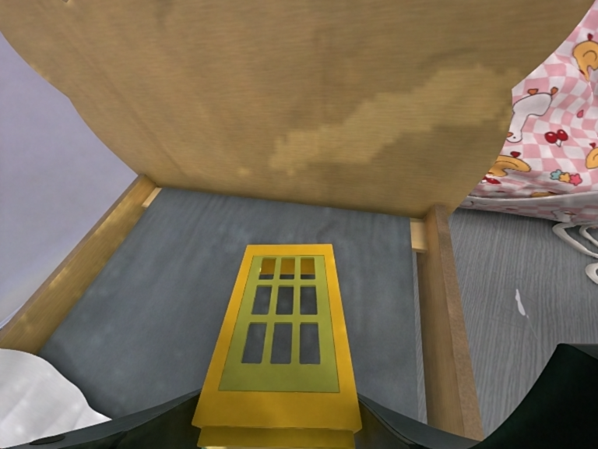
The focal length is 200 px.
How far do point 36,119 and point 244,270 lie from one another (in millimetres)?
373

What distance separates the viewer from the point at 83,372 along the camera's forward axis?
0.172m

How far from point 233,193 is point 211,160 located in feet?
0.175

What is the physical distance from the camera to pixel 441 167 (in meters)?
0.151

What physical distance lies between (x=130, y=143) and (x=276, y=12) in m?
0.217

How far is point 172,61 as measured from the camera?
0.134 meters

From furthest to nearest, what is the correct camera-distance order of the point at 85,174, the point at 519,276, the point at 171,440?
the point at 85,174 > the point at 519,276 > the point at 171,440

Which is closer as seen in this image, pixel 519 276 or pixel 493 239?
pixel 519 276

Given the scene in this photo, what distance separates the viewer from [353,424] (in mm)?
71

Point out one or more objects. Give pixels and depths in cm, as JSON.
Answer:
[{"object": "yellow toy block", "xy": [265, 390], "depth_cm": 8.0}]

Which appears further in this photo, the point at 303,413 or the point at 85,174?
the point at 85,174

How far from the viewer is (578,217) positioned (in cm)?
23.1

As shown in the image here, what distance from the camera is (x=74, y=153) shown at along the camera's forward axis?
0.295 m

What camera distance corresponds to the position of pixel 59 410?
0.147 m

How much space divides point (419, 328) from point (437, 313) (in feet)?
0.286

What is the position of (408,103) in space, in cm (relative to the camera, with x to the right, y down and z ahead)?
(6.7, -7.4, 12.0)

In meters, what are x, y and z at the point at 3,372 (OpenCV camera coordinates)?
(-0.225, 0.113, 0.149)

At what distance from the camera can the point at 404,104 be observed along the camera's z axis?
0.121 metres
